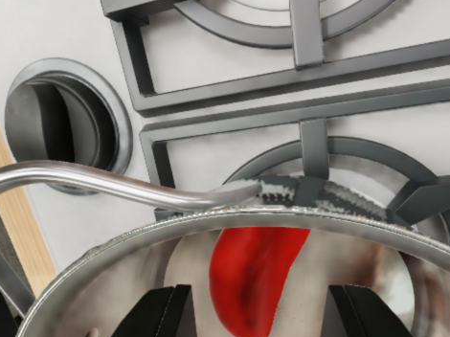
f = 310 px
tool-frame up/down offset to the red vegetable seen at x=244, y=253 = 20 mm up
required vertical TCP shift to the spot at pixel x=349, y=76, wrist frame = 68 mm up
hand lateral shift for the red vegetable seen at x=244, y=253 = 5 mm to the left
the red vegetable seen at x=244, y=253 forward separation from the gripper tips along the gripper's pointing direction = 10 mm
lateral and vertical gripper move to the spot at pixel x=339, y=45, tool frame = 30 mm to the right and 77 mm up
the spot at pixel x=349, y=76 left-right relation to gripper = right
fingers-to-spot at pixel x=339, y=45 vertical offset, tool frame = 77 mm up
